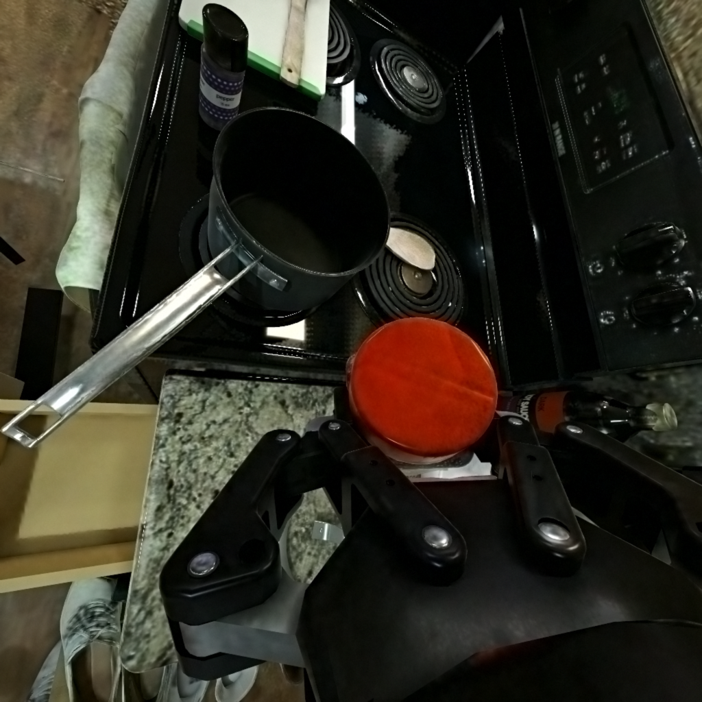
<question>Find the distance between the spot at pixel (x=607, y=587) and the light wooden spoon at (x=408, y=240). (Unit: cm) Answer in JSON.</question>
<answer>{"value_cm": 48.4}</answer>
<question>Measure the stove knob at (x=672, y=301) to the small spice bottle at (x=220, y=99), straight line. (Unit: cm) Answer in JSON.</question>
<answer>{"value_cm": 55.9}</answer>
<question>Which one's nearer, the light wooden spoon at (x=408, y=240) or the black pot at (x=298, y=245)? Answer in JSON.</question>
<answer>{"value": "black pot"}</answer>
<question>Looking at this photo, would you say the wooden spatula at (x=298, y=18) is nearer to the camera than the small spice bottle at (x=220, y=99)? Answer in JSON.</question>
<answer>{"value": false}</answer>
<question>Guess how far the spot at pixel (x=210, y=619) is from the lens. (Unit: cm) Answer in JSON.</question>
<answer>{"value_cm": 6.1}</answer>
